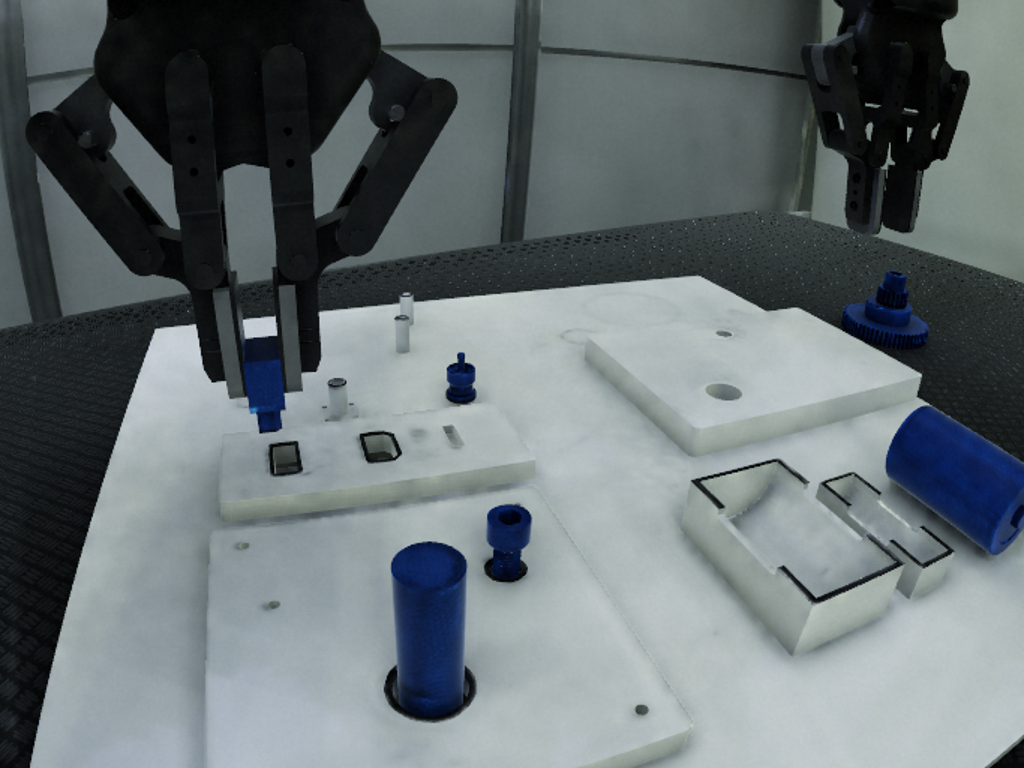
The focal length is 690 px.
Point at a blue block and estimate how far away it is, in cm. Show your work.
Pixel: (273, 395)
Opposite edges: (258, 337), (271, 431)
Size in pixels = √((271 − 258)² + (431 − 337)²) = 95 px
Real size ≈ 3.2 cm
Depth = focal length × real size / size in pixels = 690 × 3.2 / 95 = 23.2 cm
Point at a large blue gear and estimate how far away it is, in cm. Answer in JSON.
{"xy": [859, 315], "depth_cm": 38.7}
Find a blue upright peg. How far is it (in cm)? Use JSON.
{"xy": [420, 602], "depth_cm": 13.1}
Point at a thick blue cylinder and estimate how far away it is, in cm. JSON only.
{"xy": [990, 507], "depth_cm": 16.9}
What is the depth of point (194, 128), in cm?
17.7
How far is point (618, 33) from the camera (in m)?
1.420
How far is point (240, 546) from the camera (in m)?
0.206
